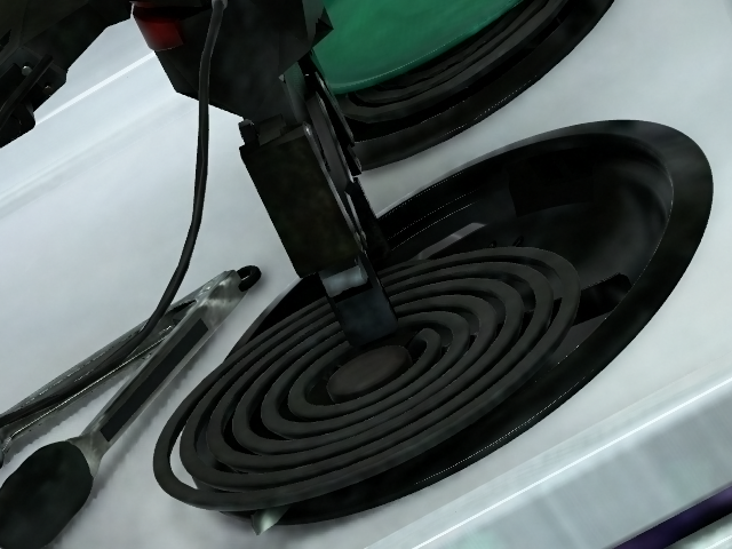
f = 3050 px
Checking point (117, 144) against point (599, 76), the one with less depth is point (599, 76).
From point (117, 144) to point (610, 454) it is 0.58 m.
distance from point (318, 212) to point (22, 370) is roughly 0.31 m
